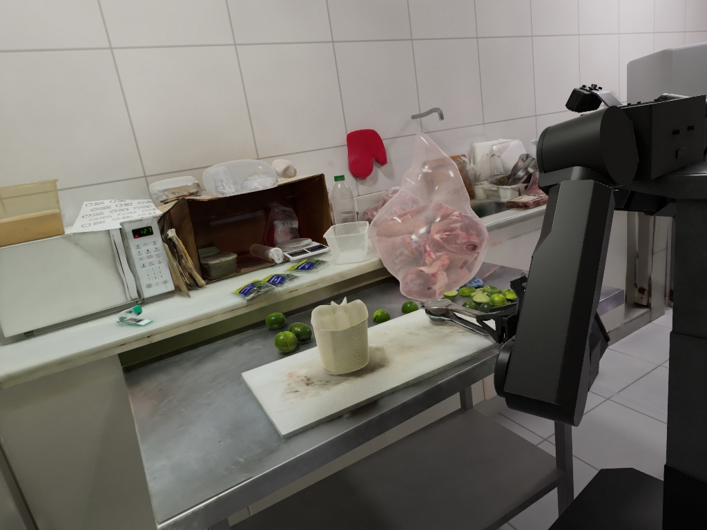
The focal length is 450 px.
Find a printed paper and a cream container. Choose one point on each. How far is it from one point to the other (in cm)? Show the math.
Printed paper: at (119, 212), depth: about 137.8 cm
Cream container: at (336, 321), depth: about 102.1 cm
Offset in the image plane: about 73.8 cm
Depth offset = 137.8 - 102.1 = 35.7 cm
Distance = sqrt(offset in the image plane^2 + depth offset^2) = sqrt(73.8^2 + 35.7^2) = 82.0 cm
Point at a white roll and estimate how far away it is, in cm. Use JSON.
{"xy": [270, 252], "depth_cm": 159.8}
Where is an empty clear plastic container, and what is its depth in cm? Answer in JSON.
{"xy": [353, 246], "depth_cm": 146.8}
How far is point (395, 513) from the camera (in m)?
1.33
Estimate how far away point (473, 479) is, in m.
1.41
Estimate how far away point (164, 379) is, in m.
1.08
